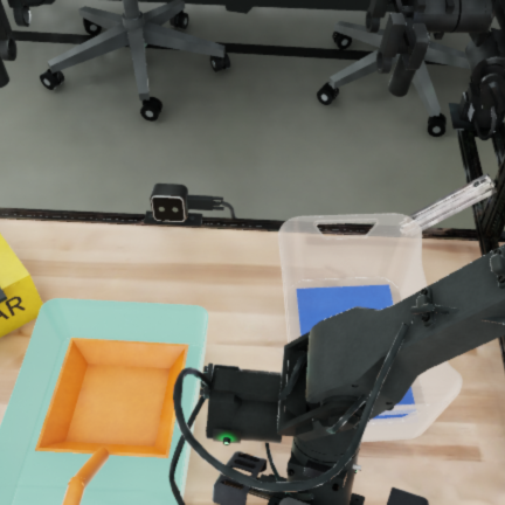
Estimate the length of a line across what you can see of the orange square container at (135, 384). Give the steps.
Actual size ≈ 13.4 cm
Opposite edges: (48, 410), (172, 433)
Apparent size = √((172 - 48)² + (433 - 410)²) = 126 px
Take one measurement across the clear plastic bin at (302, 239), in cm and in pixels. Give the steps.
Actual size ≈ 17.3 cm
Opposite edges: (283, 280), (423, 267)
Apparent size = √((423 - 283)² + (280 - 267)²) = 141 px
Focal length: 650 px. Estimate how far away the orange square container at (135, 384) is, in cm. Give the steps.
Distance = focal length · actual size / apparent size = 650 · 13.4 / 126 = 69.1 cm
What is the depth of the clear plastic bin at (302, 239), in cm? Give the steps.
Distance = focal length · actual size / apparent size = 650 · 17.3 / 141 = 79.8 cm
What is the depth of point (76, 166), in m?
2.16
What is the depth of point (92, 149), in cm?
221.7
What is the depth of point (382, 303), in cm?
81.2
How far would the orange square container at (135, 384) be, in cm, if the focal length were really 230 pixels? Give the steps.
Distance = focal length · actual size / apparent size = 230 · 13.4 / 126 = 24.5 cm
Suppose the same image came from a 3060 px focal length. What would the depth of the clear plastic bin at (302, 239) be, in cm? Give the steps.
Distance = focal length · actual size / apparent size = 3060 · 17.3 / 141 = 375.4 cm
